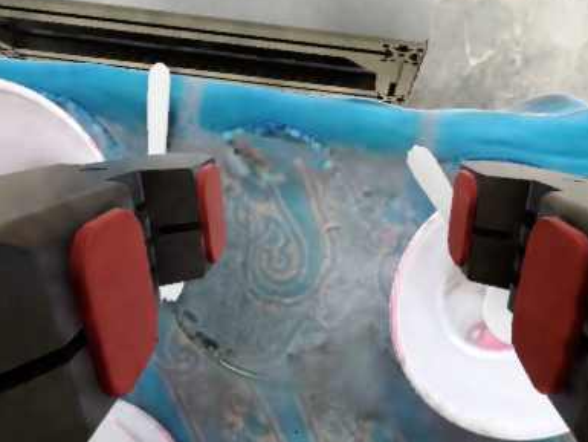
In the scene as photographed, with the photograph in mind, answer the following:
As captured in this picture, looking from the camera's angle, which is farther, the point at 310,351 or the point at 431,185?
the point at 310,351

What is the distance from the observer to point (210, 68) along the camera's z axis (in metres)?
0.510

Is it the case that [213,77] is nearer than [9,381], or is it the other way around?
[9,381]

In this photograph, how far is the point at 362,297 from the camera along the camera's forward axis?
0.268 meters

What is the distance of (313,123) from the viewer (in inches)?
10.58

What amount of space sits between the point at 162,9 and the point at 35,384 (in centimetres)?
37.6

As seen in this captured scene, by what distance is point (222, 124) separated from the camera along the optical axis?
28.1cm

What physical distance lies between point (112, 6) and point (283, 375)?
342mm

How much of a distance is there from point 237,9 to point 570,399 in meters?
0.378

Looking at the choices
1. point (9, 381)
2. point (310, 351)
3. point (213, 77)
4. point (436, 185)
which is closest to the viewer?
point (9, 381)

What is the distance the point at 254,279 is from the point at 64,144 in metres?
0.145

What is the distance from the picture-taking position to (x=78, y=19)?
0.426 metres

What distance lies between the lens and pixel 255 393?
0.282 meters

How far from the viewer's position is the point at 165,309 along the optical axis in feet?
0.962

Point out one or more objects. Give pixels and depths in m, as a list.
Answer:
- white spork (158, 130): 0.282 m

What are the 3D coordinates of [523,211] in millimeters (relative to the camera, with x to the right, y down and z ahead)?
(74, -3, 114)

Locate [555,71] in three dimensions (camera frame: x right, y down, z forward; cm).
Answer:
(48.9, -27.4, 68.7)

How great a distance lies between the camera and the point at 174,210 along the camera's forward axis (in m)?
0.132
